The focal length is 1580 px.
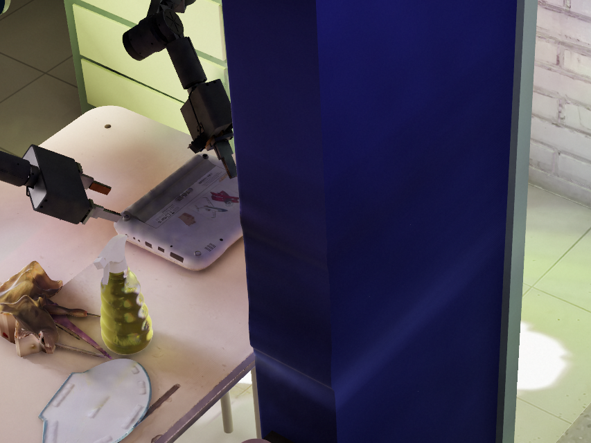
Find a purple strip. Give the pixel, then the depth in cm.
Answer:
[64, 322], 263.7 cm

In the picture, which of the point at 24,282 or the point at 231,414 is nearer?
the point at 24,282

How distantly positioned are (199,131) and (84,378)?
1.713 ft

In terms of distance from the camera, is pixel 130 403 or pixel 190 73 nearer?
pixel 130 403

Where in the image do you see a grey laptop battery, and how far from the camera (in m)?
(136,211), 2.803 m

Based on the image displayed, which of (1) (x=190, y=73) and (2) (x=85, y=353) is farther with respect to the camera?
(1) (x=190, y=73)

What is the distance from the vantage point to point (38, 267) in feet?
8.970

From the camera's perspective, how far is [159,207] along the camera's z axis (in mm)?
2815

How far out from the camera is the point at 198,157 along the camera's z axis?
9.562 feet

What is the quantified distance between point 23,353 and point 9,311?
74 mm

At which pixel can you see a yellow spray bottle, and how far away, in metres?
[131,331], 2.535 metres

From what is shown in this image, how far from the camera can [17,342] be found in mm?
2558

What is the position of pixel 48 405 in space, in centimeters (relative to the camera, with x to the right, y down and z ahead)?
(-38.9, 29.0, 248.1)

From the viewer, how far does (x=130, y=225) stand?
9.122 ft

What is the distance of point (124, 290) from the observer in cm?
249.3

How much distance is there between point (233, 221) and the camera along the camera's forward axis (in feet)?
9.138

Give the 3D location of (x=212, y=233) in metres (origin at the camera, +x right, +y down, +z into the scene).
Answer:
(-0.145, 0.021, 2.759)

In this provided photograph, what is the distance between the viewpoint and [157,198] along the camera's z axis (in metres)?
2.828

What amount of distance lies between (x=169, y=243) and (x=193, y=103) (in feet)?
0.856

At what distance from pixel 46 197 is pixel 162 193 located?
1.011 feet

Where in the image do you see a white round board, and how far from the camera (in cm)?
(111, 417), 245.5 cm
